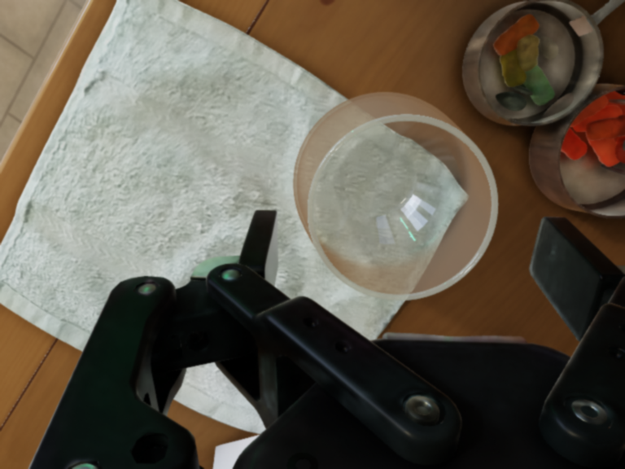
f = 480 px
Q1. Where along the depth axis is the green jelly sweet near <541, 96>, counting from the camera? (Unit: inches) A rough figure will do.
A1. 10

Q2. The point at <386, 365> — depth? (Unit: inches) A rough figure will do.
A2. 3

Q3. Estimate depth: the yellow jelly sweet near <526, 60>. (Unit: inches) A rough figure will do.
A3. 10

Q4. whether the point at <21, 95> is farther from the viewer than the stemless wine glass near <369, 167>
A4. Yes

Q5. The yellow jelly sweet near <526, 60> from the orange-red jelly sweet near <605, 132>, distance? (Unit: inches) A rough figure will do.
A5. 2

Q6. how far between the point at <386, 365> and the green jelly sweet near <541, 96>
(Unit: inches) A rough figure will do.
A6. 9

Q7. Which sits further from the lens, the orange-red jelly sweet near <605, 132> or the point at <556, 465>?
A7. orange-red jelly sweet near <605, 132>

